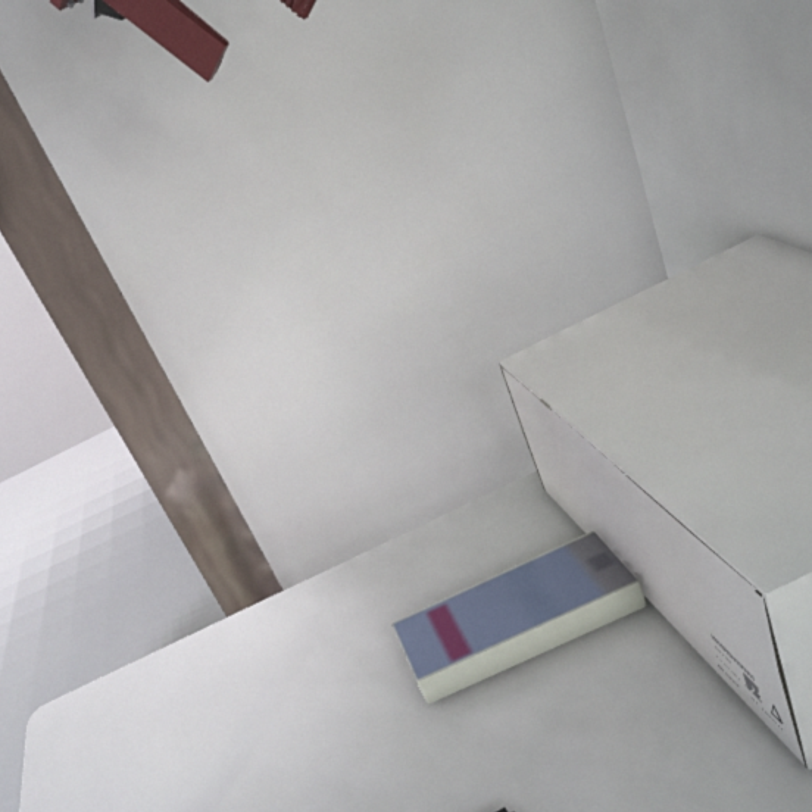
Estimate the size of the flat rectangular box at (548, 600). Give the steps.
True span ≈ 15.6 cm
Edges: (409, 663), (624, 566)
Span in pixels = √((624 - 409)² + (663 - 566)²) = 236 px
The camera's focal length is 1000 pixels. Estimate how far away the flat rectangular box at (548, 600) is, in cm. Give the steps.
Distance = focal length × true span / span in pixels = 1000 × 15.6 / 236 = 66.1 cm
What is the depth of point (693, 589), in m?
0.553
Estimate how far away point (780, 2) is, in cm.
59.7
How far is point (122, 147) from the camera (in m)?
0.800
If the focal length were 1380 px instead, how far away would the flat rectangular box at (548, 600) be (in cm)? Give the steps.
Distance = focal length × true span / span in pixels = 1380 × 15.6 / 236 = 91.2 cm
